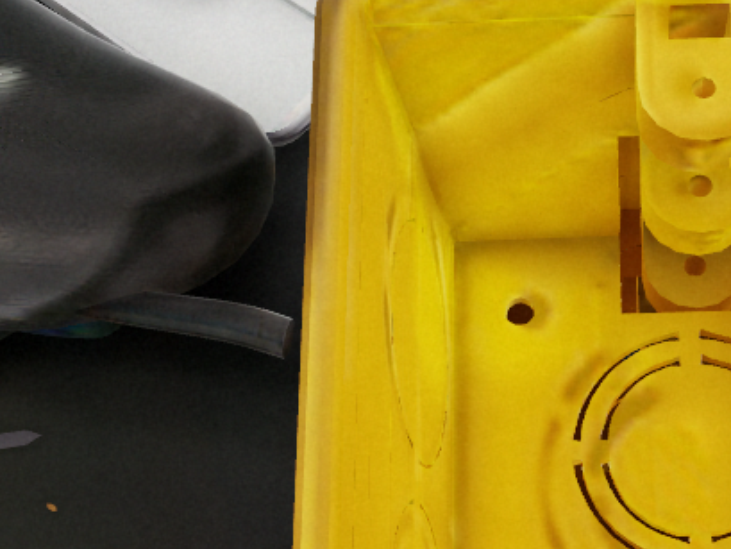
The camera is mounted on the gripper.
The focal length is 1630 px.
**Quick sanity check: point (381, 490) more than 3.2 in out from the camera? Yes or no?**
yes

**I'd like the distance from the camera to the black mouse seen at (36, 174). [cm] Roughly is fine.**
23 cm

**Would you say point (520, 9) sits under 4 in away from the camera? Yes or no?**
no

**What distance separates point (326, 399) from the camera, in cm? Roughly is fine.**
13 cm

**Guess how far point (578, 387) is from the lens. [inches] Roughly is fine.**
7 in

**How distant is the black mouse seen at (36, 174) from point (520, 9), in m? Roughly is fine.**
0.10 m

